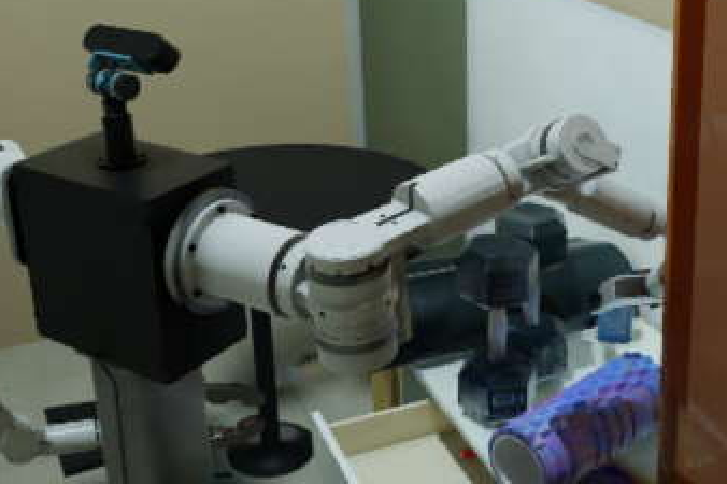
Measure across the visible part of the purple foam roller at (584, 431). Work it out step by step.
True span ~ 13.5 cm
Edge pixels: (557, 391), (605, 462)
Apparent span = sqrt((605 - 557)**2 + (462 - 391)**2) = 86 px
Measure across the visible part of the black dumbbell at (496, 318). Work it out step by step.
True span ~ 33.9 cm
Edge pixels: (496, 232), (496, 423)
Apparent span = 423 - 232 = 191 px
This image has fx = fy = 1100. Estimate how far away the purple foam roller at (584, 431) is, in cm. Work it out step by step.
Depth = focal length * true span / apparent span = 1100 * 13.5 / 86 = 172.7 cm
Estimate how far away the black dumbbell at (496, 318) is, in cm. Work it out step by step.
Depth = focal length * true span / apparent span = 1100 * 33.9 / 191 = 195.2 cm
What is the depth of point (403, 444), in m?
2.143
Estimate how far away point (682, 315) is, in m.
1.430
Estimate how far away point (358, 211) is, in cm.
289.5
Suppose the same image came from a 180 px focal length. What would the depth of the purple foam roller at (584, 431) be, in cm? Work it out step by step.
Depth = focal length * true span / apparent span = 180 * 13.5 / 86 = 28.3 cm
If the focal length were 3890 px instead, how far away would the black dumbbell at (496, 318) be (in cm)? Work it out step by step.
Depth = focal length * true span / apparent span = 3890 * 33.9 / 191 = 690.4 cm
